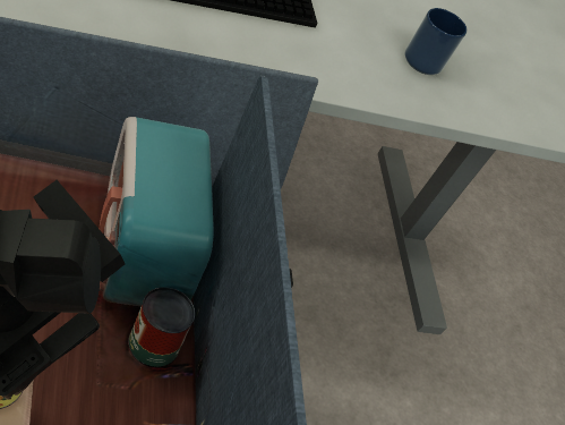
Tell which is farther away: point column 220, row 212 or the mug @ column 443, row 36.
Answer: The mug @ column 443, row 36
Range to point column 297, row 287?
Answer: About 201 centimetres
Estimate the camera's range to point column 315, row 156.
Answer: About 236 centimetres
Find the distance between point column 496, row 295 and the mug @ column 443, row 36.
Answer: About 104 centimetres
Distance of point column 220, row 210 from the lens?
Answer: About 99 centimetres
